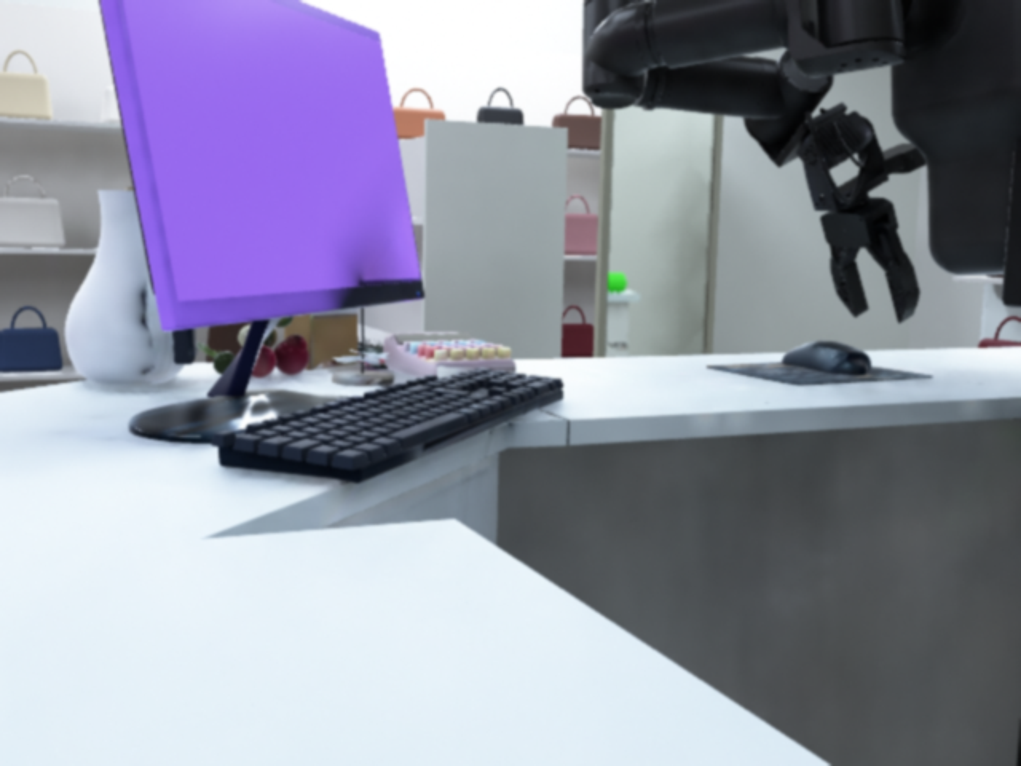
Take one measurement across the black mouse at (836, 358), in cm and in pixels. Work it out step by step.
Real size ≈ 10.7 cm
Edges: (788, 351), (870, 363)
Size in pixels = √((870 - 788)² + (363 - 351)²) = 83 px
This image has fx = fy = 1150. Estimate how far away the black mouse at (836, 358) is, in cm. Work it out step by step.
Depth = focal length × real size / size in pixels = 1150 × 10.7 / 83 = 148.3 cm
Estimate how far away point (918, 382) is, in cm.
142.6
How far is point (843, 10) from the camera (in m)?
1.197
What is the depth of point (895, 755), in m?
1.893
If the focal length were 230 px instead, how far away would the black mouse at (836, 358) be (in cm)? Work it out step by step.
Depth = focal length × real size / size in pixels = 230 × 10.7 / 83 = 29.7 cm
